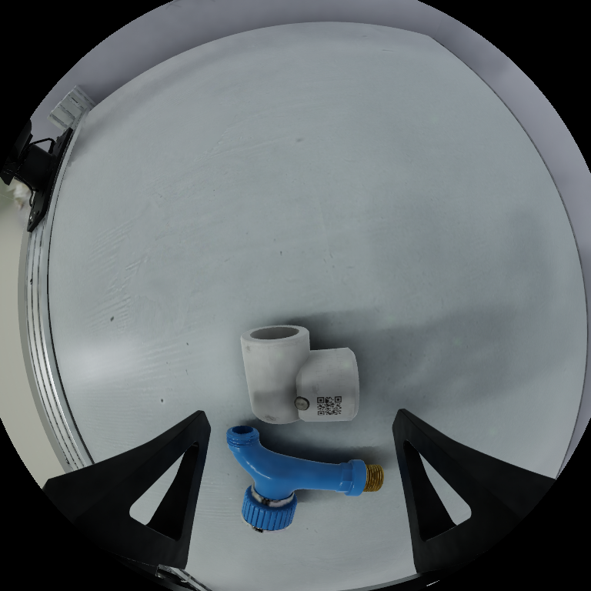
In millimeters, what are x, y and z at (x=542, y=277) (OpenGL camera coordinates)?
(254, 19, -122)

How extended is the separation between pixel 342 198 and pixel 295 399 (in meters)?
0.125

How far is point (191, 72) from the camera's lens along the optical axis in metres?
0.160

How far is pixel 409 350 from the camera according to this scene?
0.127 meters

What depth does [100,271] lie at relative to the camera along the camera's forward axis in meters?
0.144

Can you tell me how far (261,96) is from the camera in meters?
0.147

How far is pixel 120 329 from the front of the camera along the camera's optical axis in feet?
0.455

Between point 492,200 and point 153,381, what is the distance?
32.5cm

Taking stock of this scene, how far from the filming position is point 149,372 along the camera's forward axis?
135 millimetres

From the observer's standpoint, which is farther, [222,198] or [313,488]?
[222,198]

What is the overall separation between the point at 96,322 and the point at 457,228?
0.312 m

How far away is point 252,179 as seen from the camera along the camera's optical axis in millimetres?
140

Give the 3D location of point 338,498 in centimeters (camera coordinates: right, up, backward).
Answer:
(3.5, -16.2, -12.1)

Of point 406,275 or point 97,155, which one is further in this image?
point 97,155

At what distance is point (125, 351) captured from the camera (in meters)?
0.137

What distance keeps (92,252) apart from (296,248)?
0.198 meters

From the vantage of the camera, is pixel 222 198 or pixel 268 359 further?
pixel 222 198
